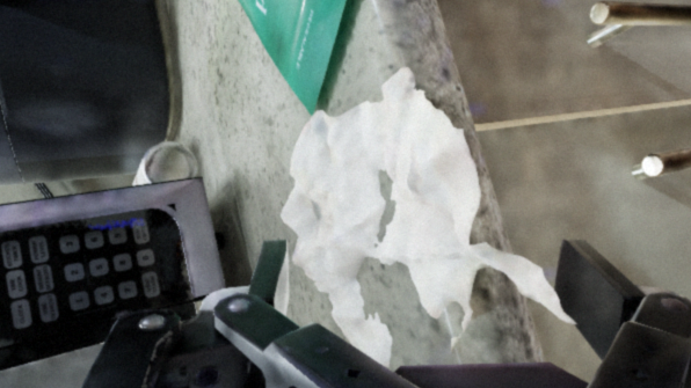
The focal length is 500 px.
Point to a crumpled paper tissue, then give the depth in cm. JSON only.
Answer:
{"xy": [355, 141], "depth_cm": 21.5}

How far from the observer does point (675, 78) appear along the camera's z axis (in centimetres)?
34.8

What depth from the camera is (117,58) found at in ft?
1.53

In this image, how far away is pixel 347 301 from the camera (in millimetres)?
250

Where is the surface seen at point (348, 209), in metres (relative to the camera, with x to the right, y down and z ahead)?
(0.001, 0.007, 0.226)

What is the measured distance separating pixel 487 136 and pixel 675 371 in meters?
0.18

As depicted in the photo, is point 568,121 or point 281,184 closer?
point 568,121

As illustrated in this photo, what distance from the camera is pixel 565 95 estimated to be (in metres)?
0.29

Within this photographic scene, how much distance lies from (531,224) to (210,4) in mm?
284

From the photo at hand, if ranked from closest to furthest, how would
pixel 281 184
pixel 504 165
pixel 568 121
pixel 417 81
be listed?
pixel 417 81 → pixel 504 165 → pixel 568 121 → pixel 281 184

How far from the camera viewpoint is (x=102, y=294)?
1.076ft

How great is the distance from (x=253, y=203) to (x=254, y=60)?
10.3 centimetres

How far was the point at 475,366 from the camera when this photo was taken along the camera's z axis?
10.0 cm

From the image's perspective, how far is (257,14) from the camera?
0.885ft

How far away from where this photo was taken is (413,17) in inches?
7.99

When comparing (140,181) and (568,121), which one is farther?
(140,181)

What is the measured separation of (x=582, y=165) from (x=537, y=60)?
0.210 feet

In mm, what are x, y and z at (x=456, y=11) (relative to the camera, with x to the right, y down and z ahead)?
(59, -97, 265)
